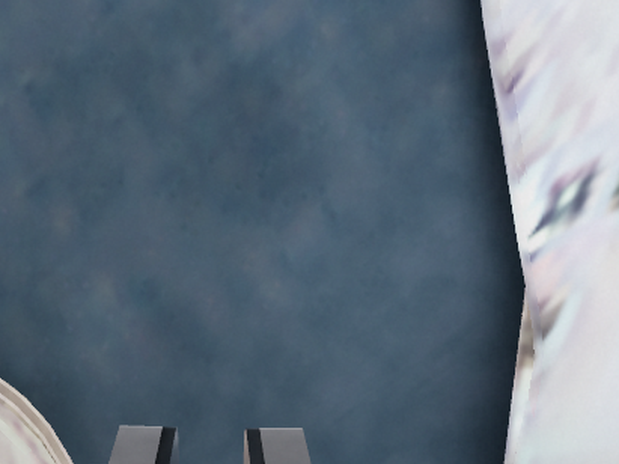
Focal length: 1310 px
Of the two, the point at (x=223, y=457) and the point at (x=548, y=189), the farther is the point at (x=223, y=457).
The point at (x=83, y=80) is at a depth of two hundred eighty-six millimetres.
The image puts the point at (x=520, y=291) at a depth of two hundred ninety-two millimetres.
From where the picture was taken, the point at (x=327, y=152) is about two hundred eighty-seven millimetres away.
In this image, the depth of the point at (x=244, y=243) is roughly two hundred ninety-two millimetres.
